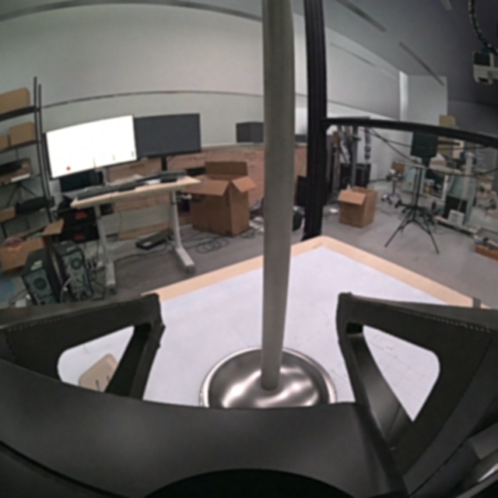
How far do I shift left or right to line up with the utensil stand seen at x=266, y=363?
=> Right by 0.016 meters
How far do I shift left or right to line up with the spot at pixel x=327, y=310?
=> Right by 0.124 meters
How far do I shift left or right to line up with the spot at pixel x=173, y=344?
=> Left by 0.103 meters
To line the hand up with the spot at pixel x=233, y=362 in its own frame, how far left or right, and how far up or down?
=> Left by 0.018 meters; down by 0.157 meters
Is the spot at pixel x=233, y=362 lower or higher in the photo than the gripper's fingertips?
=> Lower
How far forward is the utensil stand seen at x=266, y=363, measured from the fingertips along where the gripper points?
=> 0.094 meters
